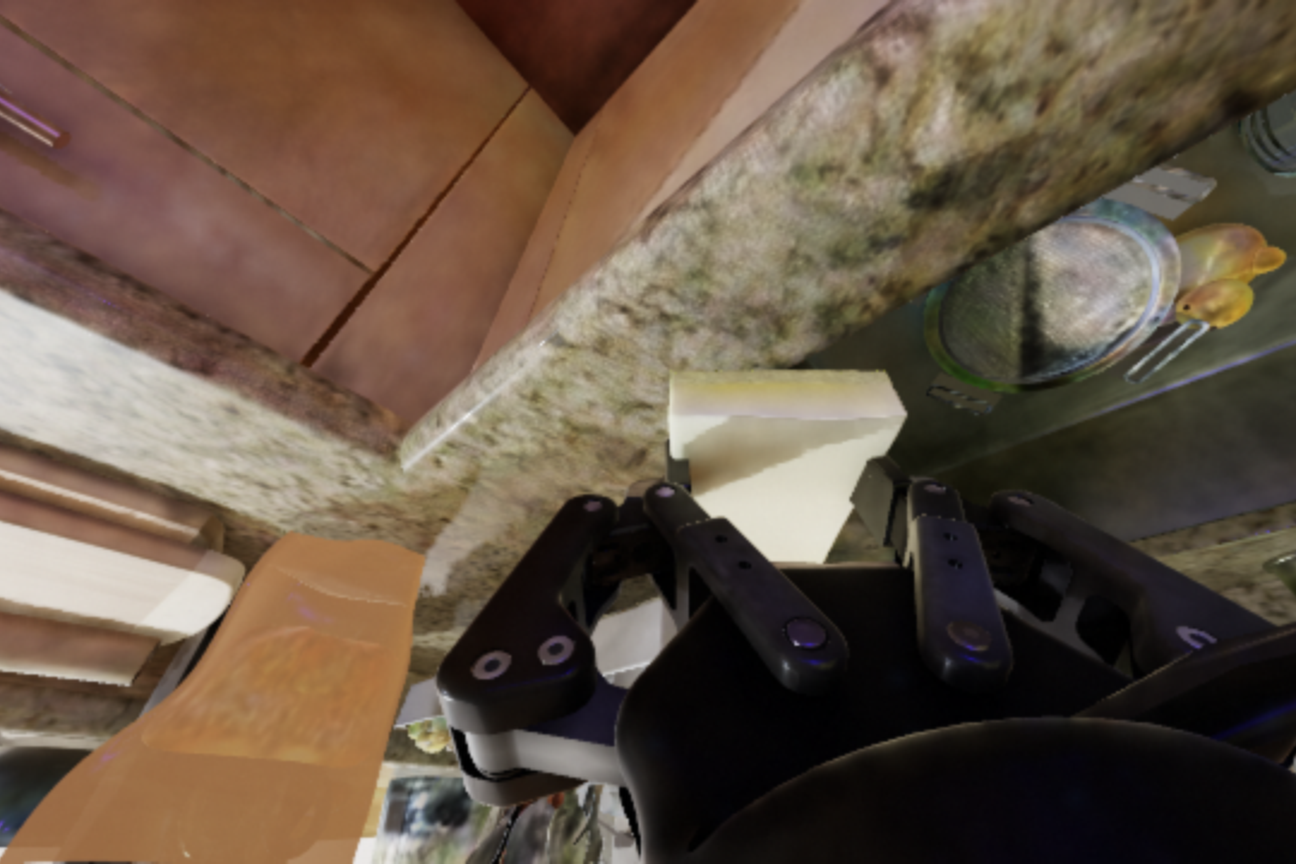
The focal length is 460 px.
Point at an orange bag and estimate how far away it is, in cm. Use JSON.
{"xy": [327, 644], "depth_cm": 30.9}
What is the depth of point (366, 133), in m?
0.427
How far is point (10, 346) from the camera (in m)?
0.222
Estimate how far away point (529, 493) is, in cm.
31.8
